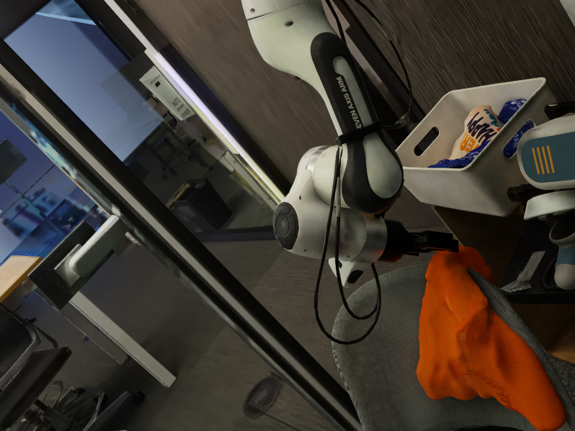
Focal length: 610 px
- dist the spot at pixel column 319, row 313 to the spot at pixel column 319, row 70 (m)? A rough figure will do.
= 2.2
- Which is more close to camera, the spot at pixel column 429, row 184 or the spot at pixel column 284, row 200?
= spot at pixel column 284, row 200
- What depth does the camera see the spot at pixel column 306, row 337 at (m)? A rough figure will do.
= 2.8
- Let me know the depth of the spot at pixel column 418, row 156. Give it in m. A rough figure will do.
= 1.7
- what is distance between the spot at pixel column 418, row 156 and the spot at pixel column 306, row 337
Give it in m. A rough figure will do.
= 1.4
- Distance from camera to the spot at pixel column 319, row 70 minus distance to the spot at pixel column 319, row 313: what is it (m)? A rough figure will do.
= -2.1
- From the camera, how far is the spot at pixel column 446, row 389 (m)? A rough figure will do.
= 1.2
